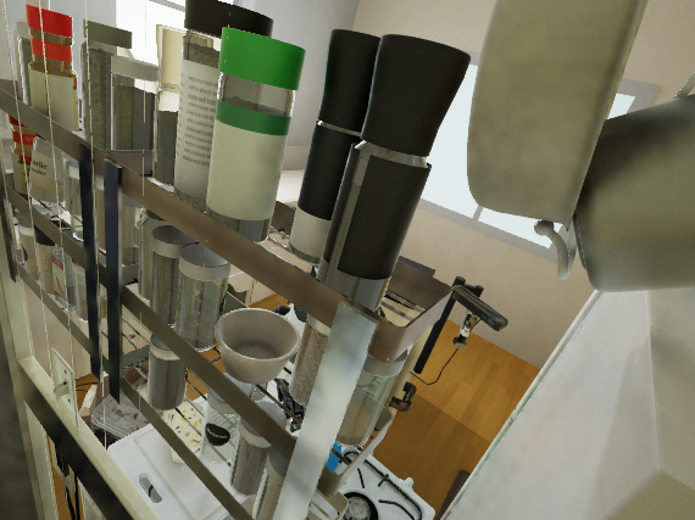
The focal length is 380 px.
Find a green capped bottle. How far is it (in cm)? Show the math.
Location: (245, 188)
Endpoints: (213, 129), (286, 144)
Size in the image = √((286 − 213)² + (144 − 129)²) = 75 px
Actual size ≈ 4.9 cm
Distance = focal length × actual size ÷ size in the image = 380 × 4.9 ÷ 75 = 24.8 cm
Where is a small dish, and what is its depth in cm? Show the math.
Location: (253, 342)
Endpoints: (220, 317), (284, 366)
Size in the image = √((284 − 220)² + (366 − 317)²) = 81 px
Actual size ≈ 7.3 cm
Distance = focal length × actual size ÷ size in the image = 380 × 7.3 ÷ 81 = 34.2 cm
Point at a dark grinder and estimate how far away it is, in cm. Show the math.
Location: (390, 152)
Endpoints: (348, 156), (425, 183)
Size in the image = √((425 − 348)² + (183 − 156)²) = 82 px
Actual size ≈ 4.3 cm
Distance = focal length × actual size ÷ size in the image = 380 × 4.3 ÷ 82 = 19.9 cm
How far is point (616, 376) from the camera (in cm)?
33.9
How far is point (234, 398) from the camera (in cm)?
31.0
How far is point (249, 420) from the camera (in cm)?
30.5
